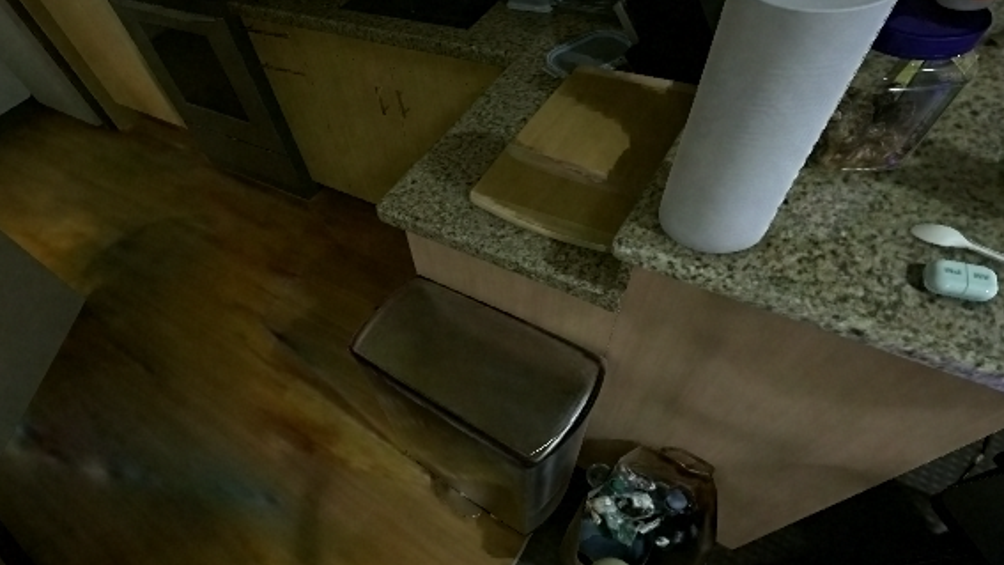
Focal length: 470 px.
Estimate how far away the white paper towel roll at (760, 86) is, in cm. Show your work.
True span ≈ 13.4 cm
Opposite edges: (708, 57), (826, 124)
Span in pixels = √((826 - 708)² + (124 - 57)²) = 136 px
Distance from the camera = focal length · true span / span in pixels = 470 · 13.4 / 136 = 46.3 cm
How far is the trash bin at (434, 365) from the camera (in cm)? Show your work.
True span ≈ 51.0 cm
Opposite edges: (350, 355), (578, 454)
Span in pixels = √((578 - 350)² + (454 - 355)²) = 249 px
Distance from the camera = focal length · true span / span in pixels = 470 · 51.0 / 249 = 96.3 cm
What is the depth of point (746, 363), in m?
0.716
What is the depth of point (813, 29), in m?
0.393
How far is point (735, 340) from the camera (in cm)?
69.3
